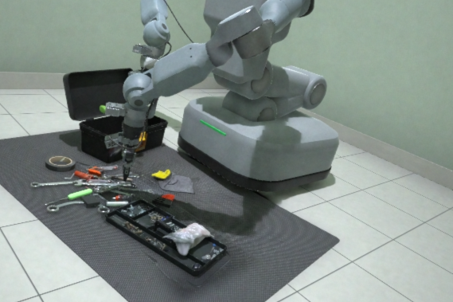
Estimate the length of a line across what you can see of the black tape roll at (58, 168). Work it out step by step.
Actual size ≈ 10.5 cm
Edge pixels: (45, 163), (75, 163)
Size in the image = 75 - 45 = 30 px
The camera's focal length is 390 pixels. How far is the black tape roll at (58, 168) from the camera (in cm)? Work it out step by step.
Depth = focal length · actual size / size in the image = 390 · 10.5 / 30 = 136.5 cm
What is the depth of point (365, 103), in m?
2.372
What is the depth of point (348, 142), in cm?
248.8
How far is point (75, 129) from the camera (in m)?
1.825
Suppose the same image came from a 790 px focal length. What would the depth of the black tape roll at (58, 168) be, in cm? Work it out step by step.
Depth = focal length · actual size / size in the image = 790 · 10.5 / 30 = 276.5 cm
